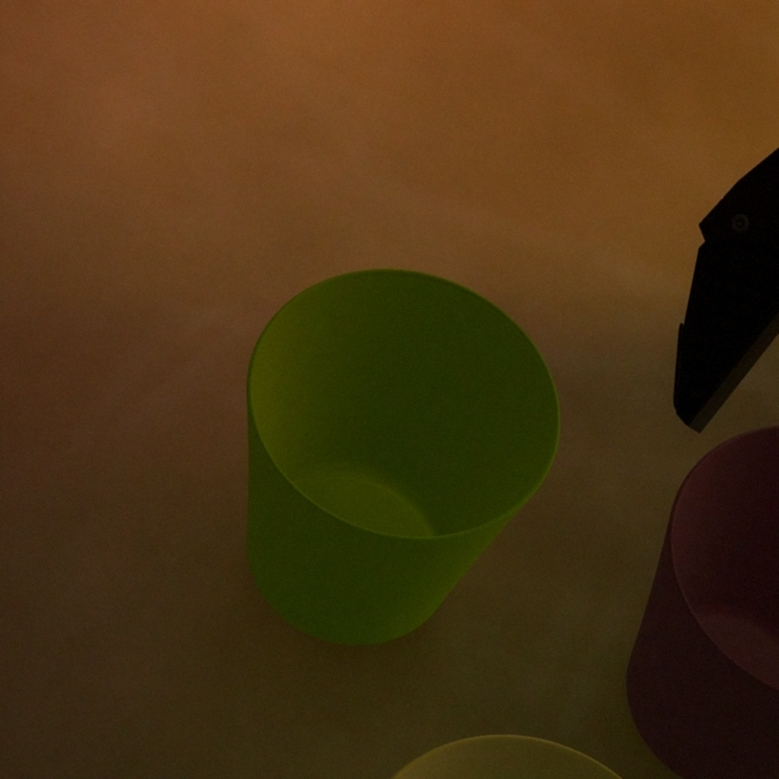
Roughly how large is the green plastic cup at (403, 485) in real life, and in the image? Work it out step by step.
True size ≈ 9.9 cm
Endpoints: (403, 269), (403, 635)
Size in pixels = 635 - 269 = 366 px
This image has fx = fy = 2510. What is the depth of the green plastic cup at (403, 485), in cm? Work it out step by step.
Distance from the camera = focal length * true size / size in pixels = 2510 * 9.9 / 366 = 67.9 cm
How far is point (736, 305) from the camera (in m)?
0.621
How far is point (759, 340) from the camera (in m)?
0.624
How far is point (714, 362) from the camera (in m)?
0.622
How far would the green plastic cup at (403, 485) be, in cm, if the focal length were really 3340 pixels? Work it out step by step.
Distance from the camera = focal length * true size / size in pixels = 3340 * 9.9 / 366 = 90.3 cm
